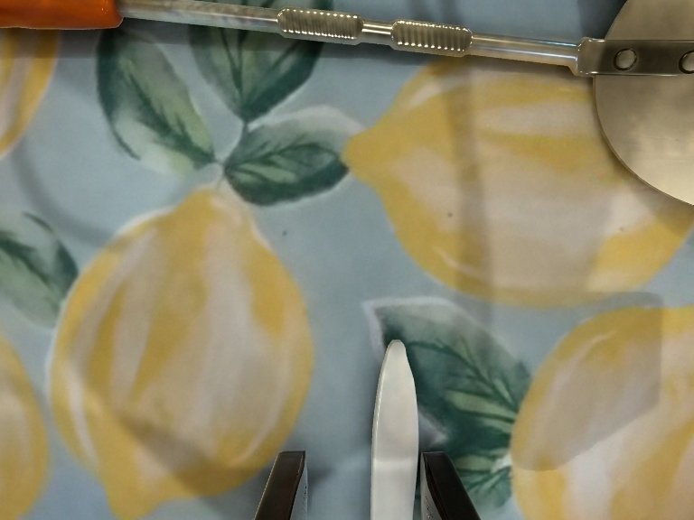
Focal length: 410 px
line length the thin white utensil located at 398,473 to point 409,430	1.2 cm.
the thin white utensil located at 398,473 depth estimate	10.6 cm.
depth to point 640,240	10.6 cm.
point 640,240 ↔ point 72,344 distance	15.0 cm.
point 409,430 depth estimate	10.6 cm.
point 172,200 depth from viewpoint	10.7 cm.
